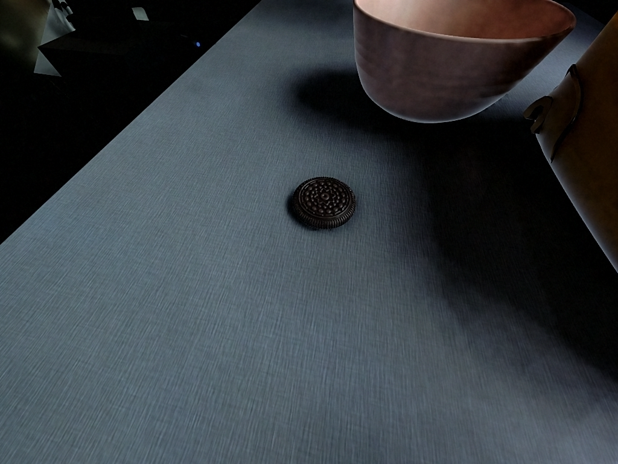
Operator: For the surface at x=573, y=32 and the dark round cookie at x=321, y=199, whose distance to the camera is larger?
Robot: surface at x=573, y=32
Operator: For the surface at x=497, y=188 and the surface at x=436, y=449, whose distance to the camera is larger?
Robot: surface at x=497, y=188
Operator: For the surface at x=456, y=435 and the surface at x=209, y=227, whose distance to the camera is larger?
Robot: surface at x=209, y=227
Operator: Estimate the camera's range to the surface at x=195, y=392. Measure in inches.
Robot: 3.9
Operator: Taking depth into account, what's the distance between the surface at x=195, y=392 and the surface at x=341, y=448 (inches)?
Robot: 2.6
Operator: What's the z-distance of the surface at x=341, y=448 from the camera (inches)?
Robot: 3.5
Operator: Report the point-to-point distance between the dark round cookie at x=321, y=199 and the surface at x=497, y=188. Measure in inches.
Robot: 5.4
